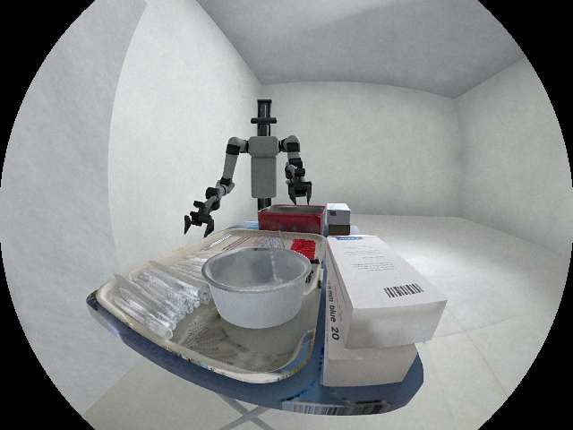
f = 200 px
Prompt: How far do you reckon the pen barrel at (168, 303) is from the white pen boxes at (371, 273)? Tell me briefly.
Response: roughly 20.2 cm

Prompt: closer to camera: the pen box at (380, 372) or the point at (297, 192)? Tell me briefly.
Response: It's the pen box at (380, 372).

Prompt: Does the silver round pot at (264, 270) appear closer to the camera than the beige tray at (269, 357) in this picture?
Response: No

